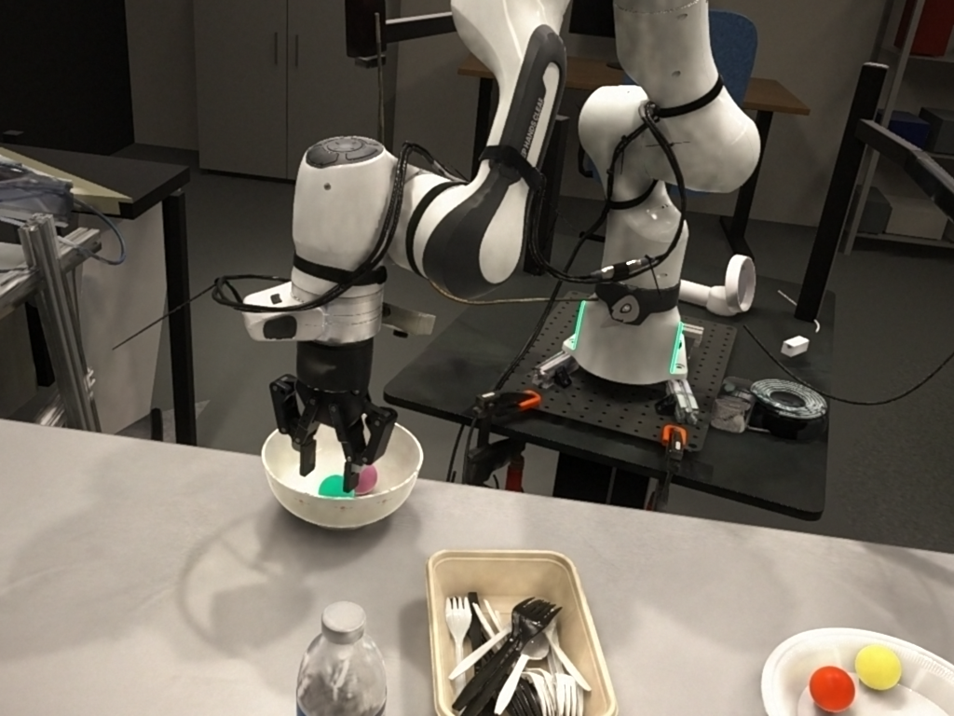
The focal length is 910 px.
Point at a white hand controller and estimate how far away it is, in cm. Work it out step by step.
Position in the image: (709, 297)
Edge pixels: (695, 303), (755, 276)
Apparent size = sqrt((755 - 695)**2 + (303 - 276)**2) = 66 px
Physical size ~ 12.0 cm
Distance from the camera = focal length * physical size / apparent size = 910 * 12.0 / 66 = 165.5 cm
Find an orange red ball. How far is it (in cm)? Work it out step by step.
Position in the image: (829, 692)
Edge pixels: (831, 665), (831, 711)
Apparent size = 711 - 665 = 46 px
Physical size ~ 3.9 cm
Distance from the camera = focal length * physical size / apparent size = 910 * 3.9 / 46 = 77.2 cm
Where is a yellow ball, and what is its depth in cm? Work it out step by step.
Position in the image: (879, 667)
Edge pixels: (863, 682), (892, 652)
Apparent size = sqrt((892 - 863)**2 + (682 - 652)**2) = 42 px
Physical size ~ 3.9 cm
Distance from the camera = focal length * physical size / apparent size = 910 * 3.9 / 42 = 84.5 cm
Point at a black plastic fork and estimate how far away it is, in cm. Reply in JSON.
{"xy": [530, 698], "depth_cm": 78.6}
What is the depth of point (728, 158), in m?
1.112
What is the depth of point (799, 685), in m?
0.856
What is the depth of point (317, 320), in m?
0.841
